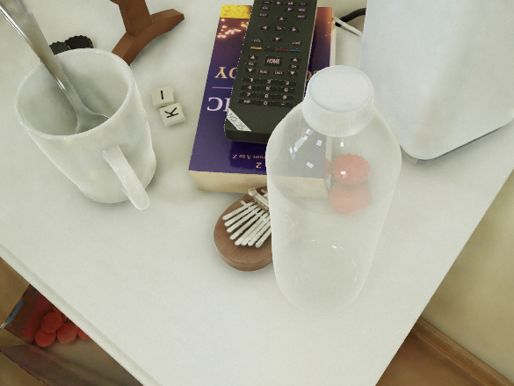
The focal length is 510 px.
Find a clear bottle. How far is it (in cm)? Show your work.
Position in the image: (342, 215)
Edges: (268, 204), (386, 214)
Apparent size = sqrt((386 - 268)**2 + (214 - 204)**2) = 118 px
Physical size ~ 5.7 cm
Distance from the camera = focal length * physical size / apparent size = 510 * 5.7 / 118 = 24.6 cm
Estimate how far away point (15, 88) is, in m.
0.487
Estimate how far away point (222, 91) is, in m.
0.429
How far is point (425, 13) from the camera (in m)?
0.305
